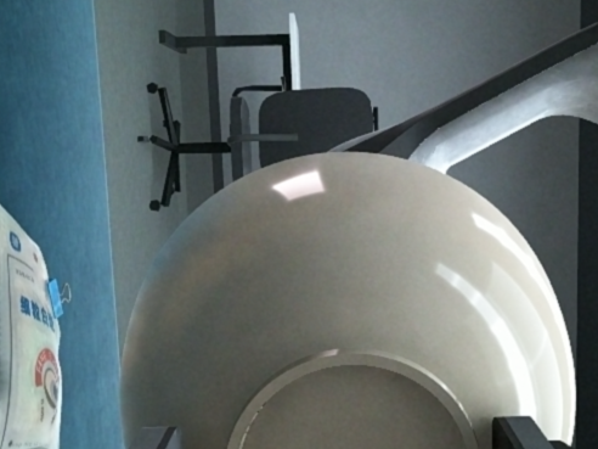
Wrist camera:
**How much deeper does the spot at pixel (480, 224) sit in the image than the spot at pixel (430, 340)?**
0.025 m

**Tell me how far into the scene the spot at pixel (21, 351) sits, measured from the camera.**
0.571 m

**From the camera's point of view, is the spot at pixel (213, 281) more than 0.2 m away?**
No

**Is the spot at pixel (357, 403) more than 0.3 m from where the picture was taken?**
No

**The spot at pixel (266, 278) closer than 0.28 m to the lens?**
Yes

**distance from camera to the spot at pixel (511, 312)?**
0.152 m

